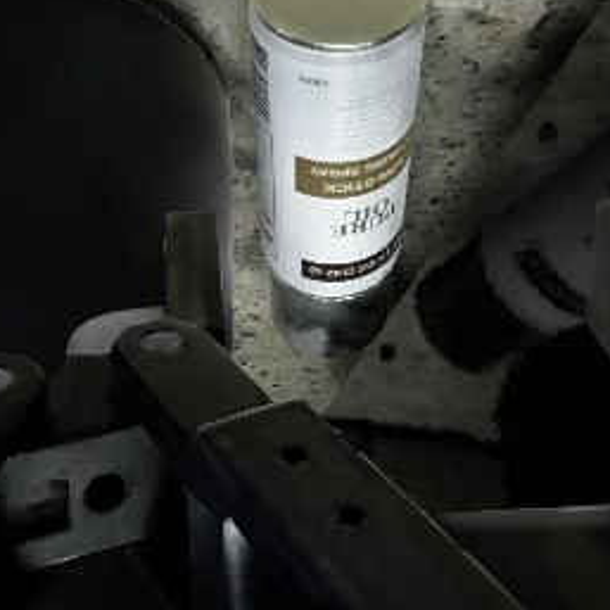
| nearer the camera, the surface at (36, 207) or the white cylinder at (309, 81) | surface at (36, 207) |
| the surface at (141, 411) depth from viewpoint (m) | 0.11 |
| the surface at (608, 544) distance from lens (m) | 0.10 |
| proximity winner the surface at (577, 124) vs the surface at (483, 153) | surface at (577, 124) |
| depth at the surface at (331, 530) (m) | 0.09 |
| the surface at (554, 276) camera distance (m) | 0.33 |
